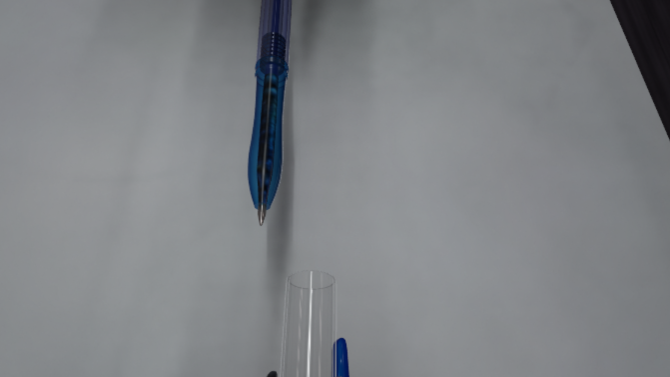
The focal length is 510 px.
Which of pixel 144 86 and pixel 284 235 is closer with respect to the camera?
pixel 284 235

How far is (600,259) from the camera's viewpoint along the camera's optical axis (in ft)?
0.59

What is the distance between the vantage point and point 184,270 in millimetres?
178

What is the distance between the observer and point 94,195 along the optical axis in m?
0.19

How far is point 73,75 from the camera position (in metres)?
0.23

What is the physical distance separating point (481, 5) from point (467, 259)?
0.450 ft

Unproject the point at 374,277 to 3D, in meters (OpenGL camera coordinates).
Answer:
(0.014, -0.031, -0.177)

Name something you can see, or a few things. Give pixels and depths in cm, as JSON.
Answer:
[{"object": "blue pen", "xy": [273, 111], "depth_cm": 14.6}]

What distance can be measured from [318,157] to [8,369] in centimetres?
12.7

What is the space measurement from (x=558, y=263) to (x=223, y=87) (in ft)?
0.50

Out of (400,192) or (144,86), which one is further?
(144,86)

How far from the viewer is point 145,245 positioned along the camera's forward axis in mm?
183

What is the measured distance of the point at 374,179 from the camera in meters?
0.20

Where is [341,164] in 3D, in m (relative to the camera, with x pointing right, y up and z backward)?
(0.003, 0.009, -0.202)

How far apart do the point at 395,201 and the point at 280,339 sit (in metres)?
0.07

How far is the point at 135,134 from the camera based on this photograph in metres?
0.21

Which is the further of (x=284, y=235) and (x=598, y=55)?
(x=598, y=55)

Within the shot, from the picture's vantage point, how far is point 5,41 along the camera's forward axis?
0.24m
